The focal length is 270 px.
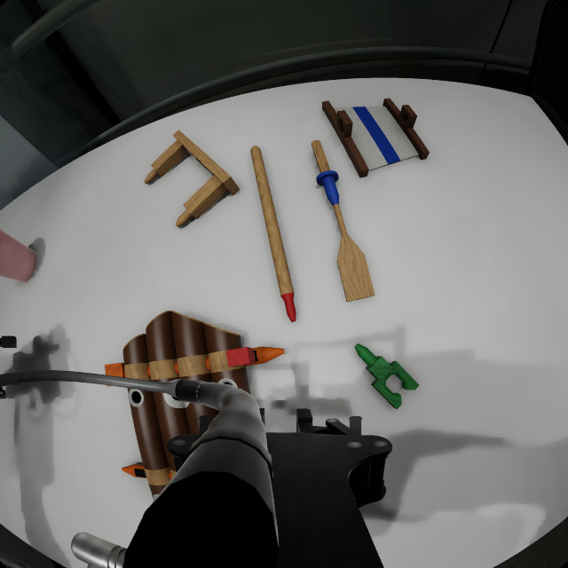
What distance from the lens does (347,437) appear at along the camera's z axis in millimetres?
101

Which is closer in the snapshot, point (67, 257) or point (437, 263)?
point (437, 263)

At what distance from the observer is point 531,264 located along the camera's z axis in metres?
0.223

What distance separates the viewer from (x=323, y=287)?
0.242 m

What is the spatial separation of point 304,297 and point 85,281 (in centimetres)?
26.3

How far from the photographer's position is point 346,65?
0.832 metres

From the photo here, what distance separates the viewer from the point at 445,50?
539 mm

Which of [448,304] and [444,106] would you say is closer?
[448,304]

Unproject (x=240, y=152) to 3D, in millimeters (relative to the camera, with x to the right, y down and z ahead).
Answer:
(-51, -156, 294)

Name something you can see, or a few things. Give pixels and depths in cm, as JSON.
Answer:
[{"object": "wooden bracket", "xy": [214, 192], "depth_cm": 26.0}, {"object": "green forked peg", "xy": [380, 384], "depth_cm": 20.3}, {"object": "oar", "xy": [360, 283], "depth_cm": 23.4}, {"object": "mast", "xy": [269, 204], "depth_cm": 25.6}, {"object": "sail", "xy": [366, 145], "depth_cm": 27.5}]

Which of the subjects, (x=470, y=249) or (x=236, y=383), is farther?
(x=470, y=249)

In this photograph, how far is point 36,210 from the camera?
12.90 inches

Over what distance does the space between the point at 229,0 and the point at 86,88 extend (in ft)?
1.804

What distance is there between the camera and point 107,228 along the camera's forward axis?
28.9cm

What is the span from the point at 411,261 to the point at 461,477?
0.224m

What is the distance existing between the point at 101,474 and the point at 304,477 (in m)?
0.300

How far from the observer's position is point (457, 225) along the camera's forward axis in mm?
244

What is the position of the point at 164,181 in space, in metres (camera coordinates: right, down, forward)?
(-0.146, -0.125, 0.296)
